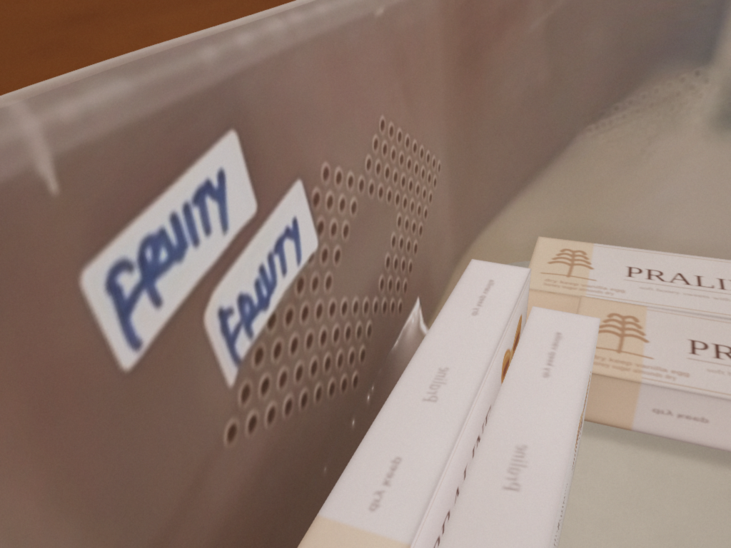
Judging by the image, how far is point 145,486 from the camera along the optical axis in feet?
0.400

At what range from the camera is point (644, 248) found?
13.56 inches

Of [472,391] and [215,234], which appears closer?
[215,234]

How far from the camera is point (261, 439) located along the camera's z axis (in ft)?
0.528

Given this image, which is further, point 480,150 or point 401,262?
point 480,150

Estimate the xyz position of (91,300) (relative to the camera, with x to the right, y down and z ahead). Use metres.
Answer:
(-0.042, 0.004, 0.107)

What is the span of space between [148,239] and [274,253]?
0.044 metres

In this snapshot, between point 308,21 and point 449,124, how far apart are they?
14.6 centimetres

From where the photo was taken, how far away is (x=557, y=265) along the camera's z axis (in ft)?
1.008

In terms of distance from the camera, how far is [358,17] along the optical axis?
197 mm

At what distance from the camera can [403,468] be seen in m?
0.161

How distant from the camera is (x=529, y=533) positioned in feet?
0.483

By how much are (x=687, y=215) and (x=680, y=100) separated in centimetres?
5.5

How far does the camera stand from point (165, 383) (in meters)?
0.126

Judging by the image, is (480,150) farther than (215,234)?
Yes

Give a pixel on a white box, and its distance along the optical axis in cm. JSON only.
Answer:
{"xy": [548, 414], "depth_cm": 18.0}

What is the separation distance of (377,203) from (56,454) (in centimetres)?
14.0

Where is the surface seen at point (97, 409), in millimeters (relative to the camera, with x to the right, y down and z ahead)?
(-42, 21, 109)
